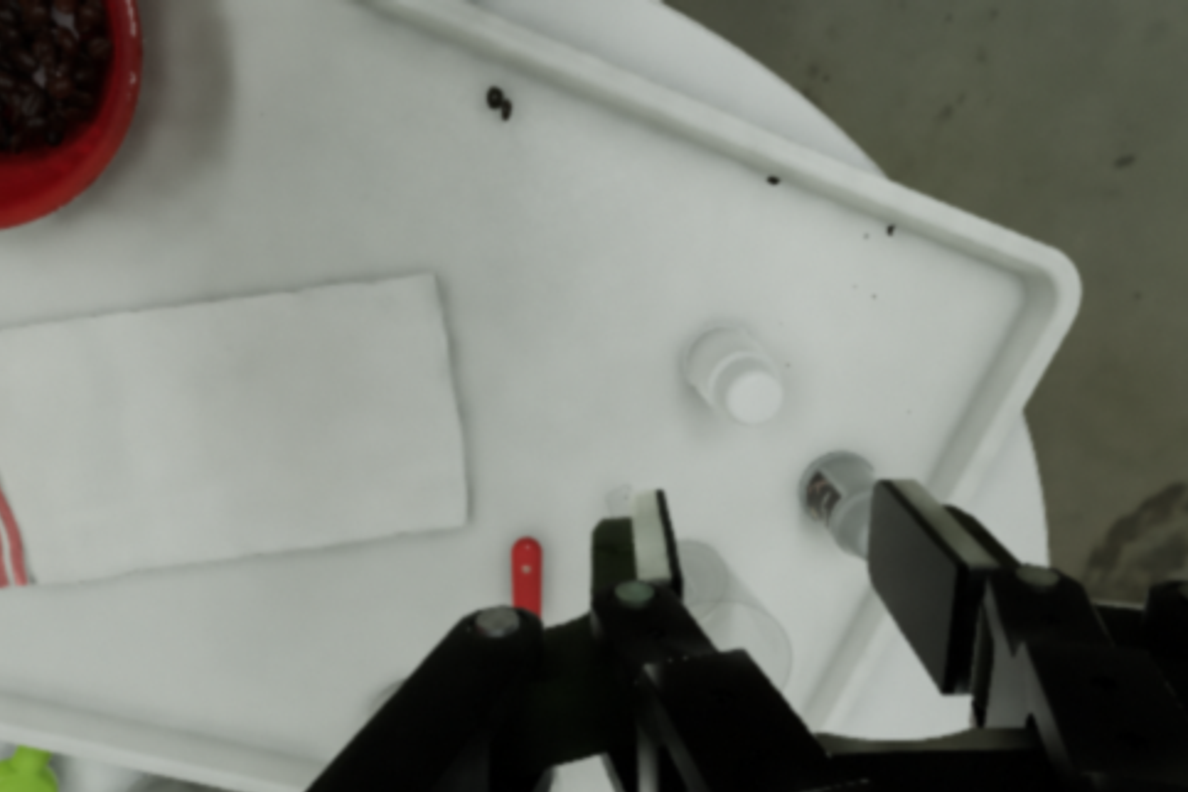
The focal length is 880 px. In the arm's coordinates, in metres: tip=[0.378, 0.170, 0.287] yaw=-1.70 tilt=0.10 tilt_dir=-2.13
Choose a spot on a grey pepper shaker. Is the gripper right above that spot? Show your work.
Grey pepper shaker: at (827, 480)
Where the gripper would land: (595, 263)
Gap right in the picture ≈ 0.121 m
Gap up in the picture ≈ -0.121 m
Picture right, in the arm's axes = (cos(yaw), sin(yaw)) = (cos(-1.70), sin(-1.70)) = (-0.129, -0.992)
Picture up, in the arm's axes = (-sin(yaw), cos(yaw)) = (0.992, -0.129)
Move = gap right * picture right + gap up * picture up = 0.121 * (-0.129, -0.992) + (-0.121) * (0.992, -0.129) = (-0.136, -0.104) m
New position = tip + move = (0.378, 0.170) + (-0.136, -0.104) = (0.242, 0.066) m
Length of the move = sqrt((-0.136)^2 + (-0.104)^2) = 0.171 m
Lined up (within 0.02 m)? 0.171 >= 0.02, so no
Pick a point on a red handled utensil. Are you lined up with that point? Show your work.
Red handled utensil: at (527, 552)
Where the gripper would land: (595, 263)
Gap right in the picture ≈ -0.045 m
Gap up in the picture ≈ -0.157 m
Picture right, in the arm's axes = (cos(yaw), sin(yaw)) = (cos(-1.70), sin(-1.70)) = (-0.129, -0.992)
Picture up, in the arm's axes = (-sin(yaw), cos(yaw)) = (0.992, -0.129)
Move = gap right * picture right + gap up * picture up = -0.045 * (-0.129, -0.992) + (-0.157) * (0.992, -0.129) = (-0.150, 0.065) m
New position = tip + move = (0.378, 0.170) + (-0.150, 0.065) = (0.228, 0.235) m
Length of the move = sqrt((-0.150)^2 + 0.065^2) = 0.163 m
Lined up (within 0.02 m)? 0.163 >= 0.02, so no
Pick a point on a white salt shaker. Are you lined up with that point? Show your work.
White salt shaker: at (702, 372)
Where the gripper would land: (595, 263)
Gap right in the picture ≈ 0.048 m
Gap up in the picture ≈ -0.051 m
Picture right, in the arm's axes = (cos(yaw), sin(yaw)) = (cos(-1.70), sin(-1.70)) = (-0.129, -0.992)
Picture up, in the arm's axes = (-sin(yaw), cos(yaw)) = (0.992, -0.129)
Move = gap right * picture right + gap up * picture up = 0.048 * (-0.129, -0.992) + (-0.051) * (0.992, -0.129) = (-0.057, -0.041) m
New position = tip + move = (0.378, 0.170) + (-0.057, -0.041) = (0.321, 0.129) m
Length of the move = sqrt((-0.057)^2 + (-0.041)^2) = 0.070 m
Lined up (within 0.02 m)? 0.070 >= 0.02, so no
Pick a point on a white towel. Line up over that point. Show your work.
White towel: at (350, 380)
Where the gripper would land: (595, 263)
Gap right in the picture ≈ -0.130 m
Gap up in the picture ≈ -0.053 m
Picture right, in the arm's axes = (cos(yaw), sin(yaw)) = (cos(-1.70), sin(-1.70)) = (-0.129, -0.992)
Picture up, in the arm's axes = (-sin(yaw), cos(yaw)) = (0.992, -0.129)
Move = gap right * picture right + gap up * picture up = -0.130 * (-0.129, -0.992) + (-0.053) * (0.992, -0.129) = (-0.036, 0.136) m
New position = tip + move = (0.378, 0.170) + (-0.036, 0.136) = (0.342, 0.306) m
Length of the move = sqrt((-0.036)^2 + 0.136^2) = 0.141 m
Already lined up (within 0.02 m)? 0.141 >= 0.02, so no
